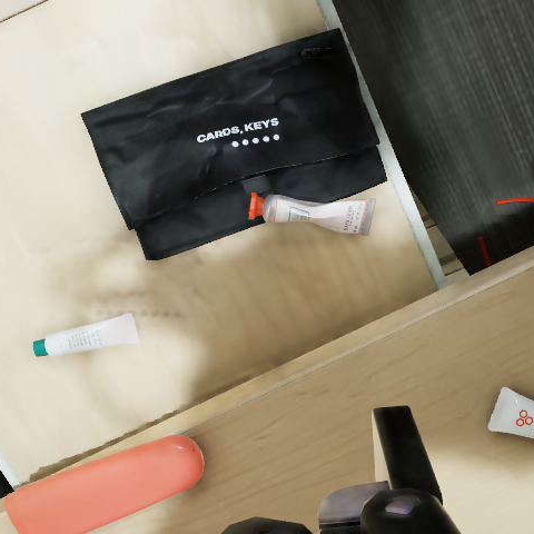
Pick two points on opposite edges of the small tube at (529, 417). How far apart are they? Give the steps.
Physical size ≈ 2.3 cm
Edges: (526, 437), (533, 401)
Apparent size = √((533 − 526)² + (437 − 401)²) = 37 px
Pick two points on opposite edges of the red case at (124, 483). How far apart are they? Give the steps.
Physical size ≈ 12.3 cm
Edges: (13, 524), (202, 455)
Apparent size = √((202 − 13)² + (524 − 455)²) = 201 px
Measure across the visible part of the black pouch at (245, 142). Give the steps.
Physical size ≈ 16.8 cm
Edges: (110, 188), (365, 103)
Apparent size = √((365 − 110)² + (188 − 103)²) = 269 px
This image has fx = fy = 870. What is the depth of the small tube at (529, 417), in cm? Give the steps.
Distance from the camera = focal length × physical size ÷ apparent size = 870 × 2.3 ÷ 37 = 54.1 cm
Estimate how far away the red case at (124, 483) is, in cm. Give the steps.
Distance from the camera = focal length × physical size ÷ apparent size = 870 × 12.3 ÷ 201 = 53.2 cm
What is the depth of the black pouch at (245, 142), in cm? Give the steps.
Distance from the camera = focal length × physical size ÷ apparent size = 870 × 16.8 ÷ 269 = 54.3 cm
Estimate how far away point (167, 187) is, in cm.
54.5
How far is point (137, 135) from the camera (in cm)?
52.8
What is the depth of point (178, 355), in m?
0.61
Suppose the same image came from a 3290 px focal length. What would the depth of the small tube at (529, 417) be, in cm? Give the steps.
Distance from the camera = focal length × physical size ÷ apparent size = 3290 × 2.3 ÷ 37 = 204.5 cm
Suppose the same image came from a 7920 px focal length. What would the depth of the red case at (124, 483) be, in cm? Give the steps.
Distance from the camera = focal length × physical size ÷ apparent size = 7920 × 12.3 ÷ 201 = 484.7 cm
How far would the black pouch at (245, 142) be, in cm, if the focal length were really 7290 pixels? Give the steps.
Distance from the camera = focal length × physical size ÷ apparent size = 7290 × 16.8 ÷ 269 = 455.3 cm
